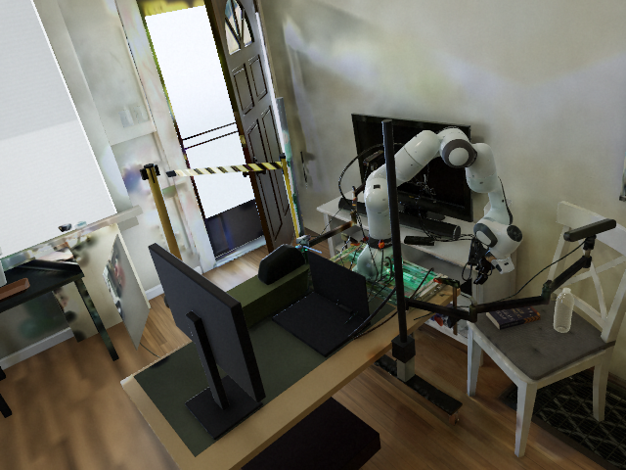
> If I'm looking through this camera, how far away is the computer monitor at pixel (x=220, y=402), in m?
1.48 metres, roughly.
> I want to know how far the open laptop computer at pixel (x=306, y=322) is from the camera. [m]
Close to 1.80 metres.
> The door at pixel (x=257, y=121) nearer to the lens than the grey seat cushion at pixel (x=557, y=349)? (Y/N)
N
> depth check: the point at (x=519, y=181) vs the point at (x=380, y=323), which is farther
the point at (x=519, y=181)
> How far off is the white chair at pixel (x=598, y=360) from whoever took this picture, in m?
The white chair at pixel (x=598, y=360) sits about 1.91 metres away.
